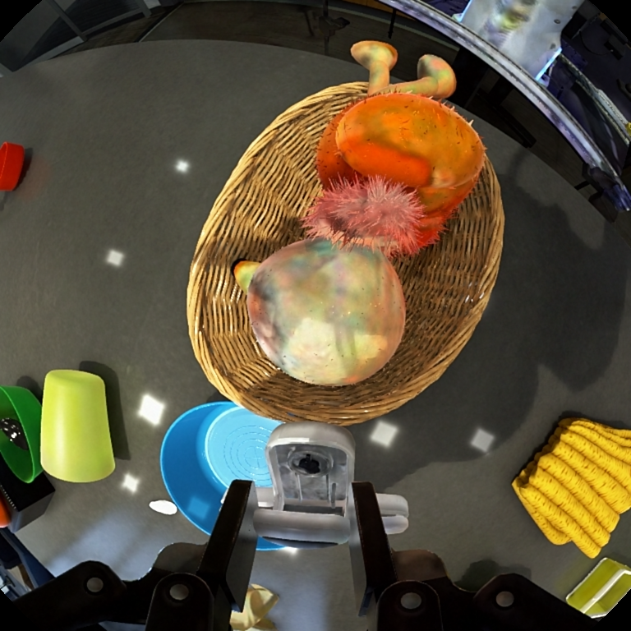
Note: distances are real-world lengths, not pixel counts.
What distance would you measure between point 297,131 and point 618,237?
35.8 centimetres

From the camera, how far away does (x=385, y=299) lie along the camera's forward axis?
0.416 ft

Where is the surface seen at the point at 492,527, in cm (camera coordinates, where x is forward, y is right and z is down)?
(19.2, 17.6, 21.0)

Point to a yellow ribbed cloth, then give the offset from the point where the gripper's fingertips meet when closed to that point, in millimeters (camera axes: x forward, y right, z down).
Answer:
[591,485], offset (70, 268, 103)

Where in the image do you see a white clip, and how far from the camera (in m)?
[299, 467], 0.097 m

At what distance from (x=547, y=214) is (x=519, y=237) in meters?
0.050

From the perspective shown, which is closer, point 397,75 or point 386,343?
point 386,343

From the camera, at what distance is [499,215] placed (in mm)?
136

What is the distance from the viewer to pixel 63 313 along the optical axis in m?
0.214

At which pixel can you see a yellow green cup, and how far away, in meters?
[84,438], 0.161 meters

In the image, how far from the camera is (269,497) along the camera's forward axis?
0.109 m

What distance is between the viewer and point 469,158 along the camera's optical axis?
105 mm

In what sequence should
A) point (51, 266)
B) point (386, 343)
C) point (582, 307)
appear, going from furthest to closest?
point (51, 266) > point (582, 307) > point (386, 343)

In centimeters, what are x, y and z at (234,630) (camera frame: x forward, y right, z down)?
(17.3, -9.1, 35.6)

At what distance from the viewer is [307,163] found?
18.4 cm

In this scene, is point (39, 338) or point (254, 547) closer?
point (254, 547)

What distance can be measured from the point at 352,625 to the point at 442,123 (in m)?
0.467

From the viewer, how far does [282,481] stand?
104 millimetres

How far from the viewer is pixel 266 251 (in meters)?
0.186

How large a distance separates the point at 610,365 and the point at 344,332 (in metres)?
0.311
